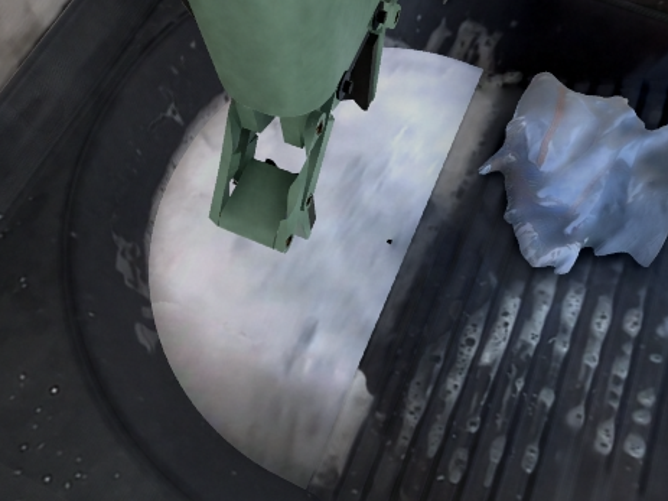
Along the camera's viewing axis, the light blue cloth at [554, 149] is 37.1cm out.
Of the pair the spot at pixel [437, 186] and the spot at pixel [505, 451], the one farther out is the spot at pixel [437, 186].
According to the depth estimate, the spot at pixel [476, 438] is 31.9cm from the camera.
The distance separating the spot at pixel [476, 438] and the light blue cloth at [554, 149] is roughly 23.8cm.
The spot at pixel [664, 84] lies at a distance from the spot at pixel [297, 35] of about 42.5cm.
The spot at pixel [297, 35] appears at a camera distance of 11.0cm.
